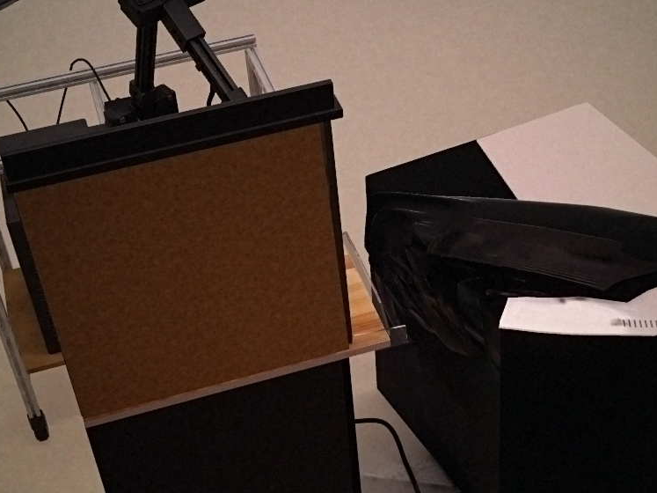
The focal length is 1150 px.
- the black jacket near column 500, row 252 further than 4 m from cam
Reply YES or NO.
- NO
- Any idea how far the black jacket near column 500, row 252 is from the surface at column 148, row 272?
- approximately 0.53 m
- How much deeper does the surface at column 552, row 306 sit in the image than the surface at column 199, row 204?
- approximately 0.31 m
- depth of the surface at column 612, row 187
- approximately 1.75 m
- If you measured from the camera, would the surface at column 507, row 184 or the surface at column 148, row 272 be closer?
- the surface at column 148, row 272
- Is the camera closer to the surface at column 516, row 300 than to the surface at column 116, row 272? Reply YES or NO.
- NO
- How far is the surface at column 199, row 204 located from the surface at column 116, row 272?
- approximately 0.12 m
